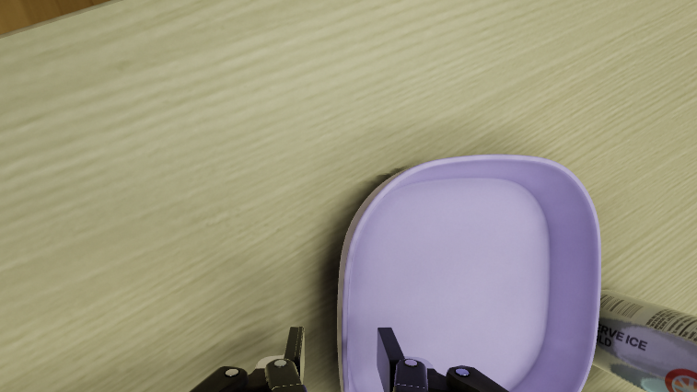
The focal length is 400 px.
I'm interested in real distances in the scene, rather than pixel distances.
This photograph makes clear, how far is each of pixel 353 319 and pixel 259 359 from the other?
5.8 cm

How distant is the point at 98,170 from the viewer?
18.0 cm

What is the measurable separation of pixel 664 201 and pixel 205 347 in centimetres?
36.9

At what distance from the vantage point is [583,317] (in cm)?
28.3

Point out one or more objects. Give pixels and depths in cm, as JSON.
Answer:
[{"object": "seltzer can", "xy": [679, 347], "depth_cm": 24.9}]

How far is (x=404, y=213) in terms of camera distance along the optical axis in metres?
0.244

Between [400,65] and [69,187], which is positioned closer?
[69,187]

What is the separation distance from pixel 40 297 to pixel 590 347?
12.79 inches

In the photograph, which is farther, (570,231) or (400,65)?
(570,231)

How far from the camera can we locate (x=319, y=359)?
23.4cm

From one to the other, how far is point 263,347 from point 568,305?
0.691ft

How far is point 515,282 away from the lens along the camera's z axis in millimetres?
283

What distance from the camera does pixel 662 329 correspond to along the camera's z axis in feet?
0.857

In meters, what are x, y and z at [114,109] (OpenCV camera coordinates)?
(-0.111, -0.040, 0.180)

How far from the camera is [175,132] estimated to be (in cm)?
19.2

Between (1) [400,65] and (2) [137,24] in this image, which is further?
(1) [400,65]

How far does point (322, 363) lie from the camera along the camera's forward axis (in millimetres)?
235

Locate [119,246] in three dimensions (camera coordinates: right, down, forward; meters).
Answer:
(-0.112, 0.024, 0.186)
